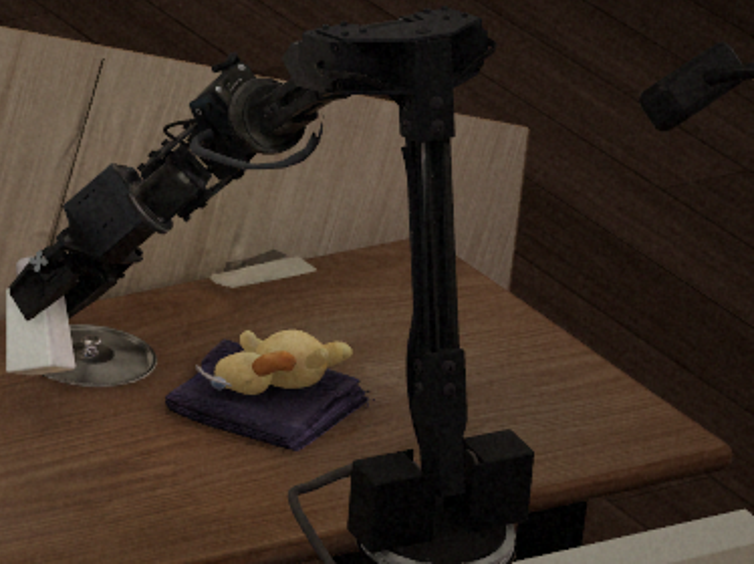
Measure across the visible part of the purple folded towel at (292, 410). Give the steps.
Actual size ≈ 12.4 cm
Opposite edges: (177, 414), (358, 408)
Size in the image = √((358 − 177)² + (414 − 408)²) = 181 px
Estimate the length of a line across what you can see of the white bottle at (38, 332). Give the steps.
Actual size ≈ 4.2 cm
Opposite edges: (6, 332), (70, 332)
Size in the image = 70 − 6 = 64 px
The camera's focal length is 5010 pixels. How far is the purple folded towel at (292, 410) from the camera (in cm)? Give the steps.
Distance from the camera = focal length × actual size ÷ size in the image = 5010 × 12.4 ÷ 181 = 343.2 cm
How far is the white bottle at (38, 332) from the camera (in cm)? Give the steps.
Distance from the camera = focal length × actual size ÷ size in the image = 5010 × 4.2 ÷ 64 = 328.8 cm
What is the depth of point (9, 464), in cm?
324.4
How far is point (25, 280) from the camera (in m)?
3.218
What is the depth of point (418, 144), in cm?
291.6
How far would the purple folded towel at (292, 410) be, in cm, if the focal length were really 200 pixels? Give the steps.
Distance from the camera = focal length × actual size ÷ size in the image = 200 × 12.4 ÷ 181 = 13.7 cm
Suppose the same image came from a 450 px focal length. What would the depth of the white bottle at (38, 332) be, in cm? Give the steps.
Distance from the camera = focal length × actual size ÷ size in the image = 450 × 4.2 ÷ 64 = 29.5 cm
